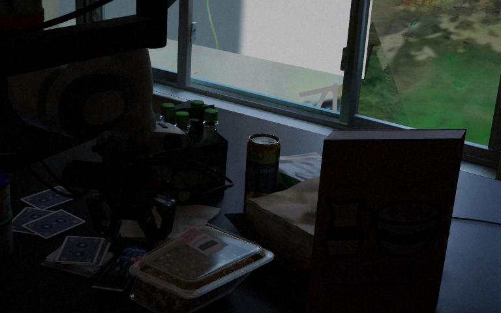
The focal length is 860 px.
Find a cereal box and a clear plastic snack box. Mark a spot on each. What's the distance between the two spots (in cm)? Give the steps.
Cereal box: at (370, 208), depth ~ 116.1 cm
Clear plastic snack box: at (218, 270), depth ~ 119.2 cm
Difference in the image plane ~ 22.5 cm
Depth difference = 119.2 - 116.1 = 3.1 cm
Straight-line distance = sqrt(difference in the image plane**2 + depth difference**2) = sqrt(22.5**2 + 3.1**2) = 22.7 cm
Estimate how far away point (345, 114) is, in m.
2.647
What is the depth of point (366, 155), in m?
1.131
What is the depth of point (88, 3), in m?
3.065
